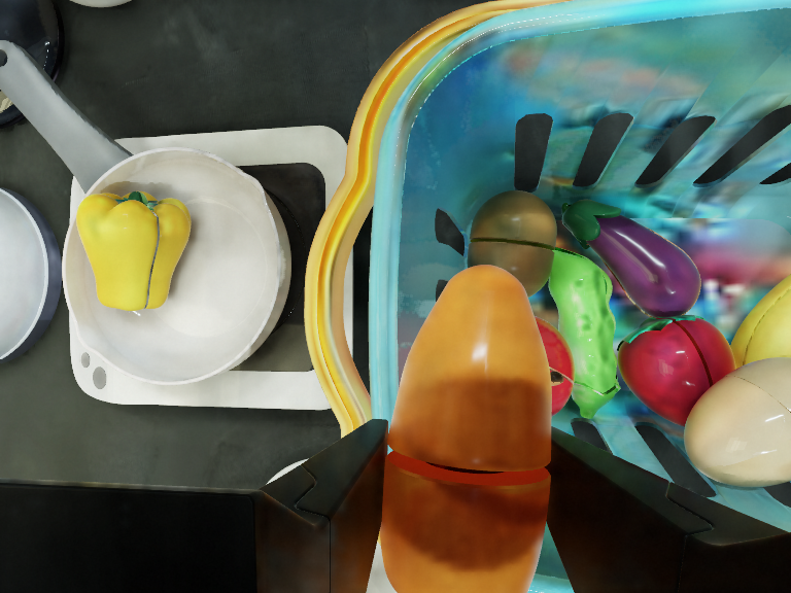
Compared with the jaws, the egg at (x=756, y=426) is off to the right.
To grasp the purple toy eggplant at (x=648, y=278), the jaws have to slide right.
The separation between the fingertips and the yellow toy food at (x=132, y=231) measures 179 millimetres.
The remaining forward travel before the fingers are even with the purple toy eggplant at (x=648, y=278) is 122 millimetres.
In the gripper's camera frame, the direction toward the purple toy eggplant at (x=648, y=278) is up.
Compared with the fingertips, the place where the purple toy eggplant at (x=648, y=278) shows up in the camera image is higher.
